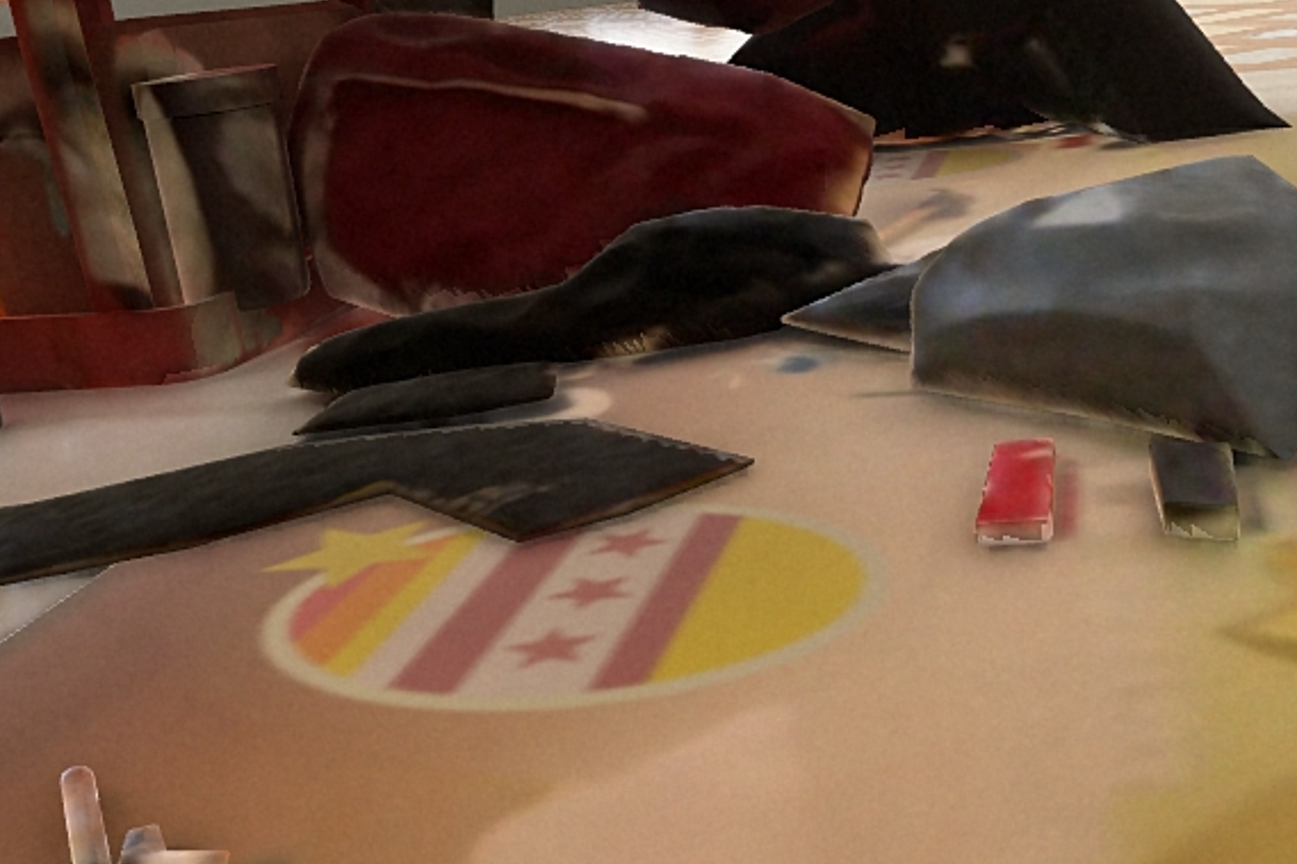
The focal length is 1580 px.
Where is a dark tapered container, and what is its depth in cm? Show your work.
Location: (242, 222)
Opposite edges: (203, 70), (246, 309)
Apparent size = sqrt((246 - 203)^2 + (309 - 70)^2) = 243 px
True size: about 11.0 cm
Depth = focal length * true size / apparent size = 1580 * 11.0 / 243 = 71.5 cm
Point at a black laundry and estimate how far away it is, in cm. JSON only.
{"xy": [641, 286], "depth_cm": 65.9}
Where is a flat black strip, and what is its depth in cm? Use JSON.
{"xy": [498, 498], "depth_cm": 49.0}
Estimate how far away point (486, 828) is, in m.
0.309
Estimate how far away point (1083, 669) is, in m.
0.341
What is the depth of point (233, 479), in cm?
54.7
